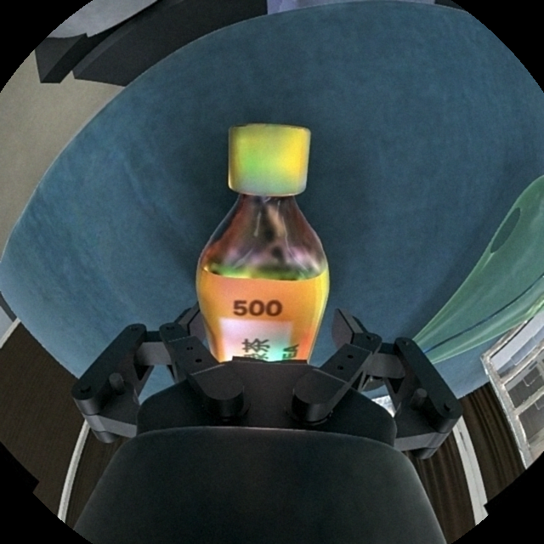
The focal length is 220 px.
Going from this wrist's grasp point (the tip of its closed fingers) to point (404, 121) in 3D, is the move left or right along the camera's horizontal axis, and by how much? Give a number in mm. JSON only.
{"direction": "right", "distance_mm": 77}

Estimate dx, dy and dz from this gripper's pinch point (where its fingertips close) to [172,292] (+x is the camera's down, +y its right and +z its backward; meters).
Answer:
(-0.014, -0.078, -0.010)

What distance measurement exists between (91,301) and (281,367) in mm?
207

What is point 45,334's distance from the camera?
222 mm

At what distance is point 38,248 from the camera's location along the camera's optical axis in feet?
0.45

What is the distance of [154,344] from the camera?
0.10 meters

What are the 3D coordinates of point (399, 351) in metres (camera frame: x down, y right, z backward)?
(0.037, 0.060, -0.090)

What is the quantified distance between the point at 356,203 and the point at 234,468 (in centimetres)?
13.6

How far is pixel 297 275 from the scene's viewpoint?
0.09 metres

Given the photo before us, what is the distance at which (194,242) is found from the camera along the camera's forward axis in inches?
5.53

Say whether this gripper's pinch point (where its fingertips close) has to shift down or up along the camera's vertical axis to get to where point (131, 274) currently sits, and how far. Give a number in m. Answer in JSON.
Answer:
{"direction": "up", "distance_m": 0.029}

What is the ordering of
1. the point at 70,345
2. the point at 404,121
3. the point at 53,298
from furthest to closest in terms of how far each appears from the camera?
the point at 70,345
the point at 53,298
the point at 404,121

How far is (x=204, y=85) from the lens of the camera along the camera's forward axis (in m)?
0.09

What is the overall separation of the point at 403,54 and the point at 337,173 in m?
0.09

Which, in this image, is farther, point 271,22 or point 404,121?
point 404,121

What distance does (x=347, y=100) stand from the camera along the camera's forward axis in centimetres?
9.2

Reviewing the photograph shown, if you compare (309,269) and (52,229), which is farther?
(52,229)

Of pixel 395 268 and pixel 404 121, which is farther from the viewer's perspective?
pixel 395 268

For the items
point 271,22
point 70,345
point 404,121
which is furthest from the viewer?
point 70,345

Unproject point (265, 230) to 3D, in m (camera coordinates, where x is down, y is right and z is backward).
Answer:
(-0.016, -0.002, -0.085)

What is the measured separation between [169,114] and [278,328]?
0.13 meters

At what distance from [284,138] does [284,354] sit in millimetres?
94

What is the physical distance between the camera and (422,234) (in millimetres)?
135

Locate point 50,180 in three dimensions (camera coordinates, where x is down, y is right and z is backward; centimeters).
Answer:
(-7.3, -17.6, -10.5)

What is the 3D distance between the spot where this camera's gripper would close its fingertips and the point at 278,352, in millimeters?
50

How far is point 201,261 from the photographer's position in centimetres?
9.2

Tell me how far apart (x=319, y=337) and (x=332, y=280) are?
0.06m
